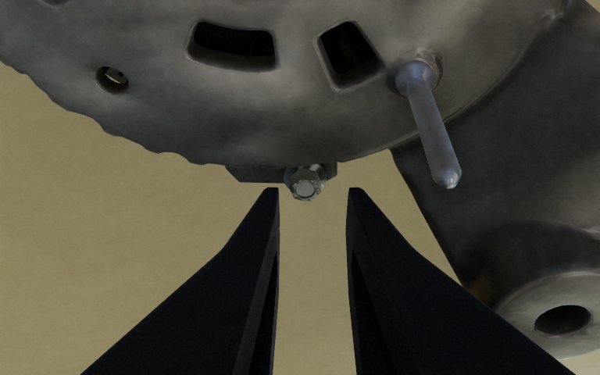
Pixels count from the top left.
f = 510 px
- Which of these two is further from the camera: pixel column 180, row 134, pixel column 133, row 292?
= pixel column 133, row 292
- Which of these two is further from the camera: pixel column 441, row 70, pixel column 131, row 336?
= pixel column 441, row 70
- Which of these two is further from the camera: pixel column 323, row 98, pixel column 211, row 317?
= pixel column 323, row 98
- How far does the camera sit from pixel column 552, row 165 (m)? Roughly is fine. Just the number.
= 0.09
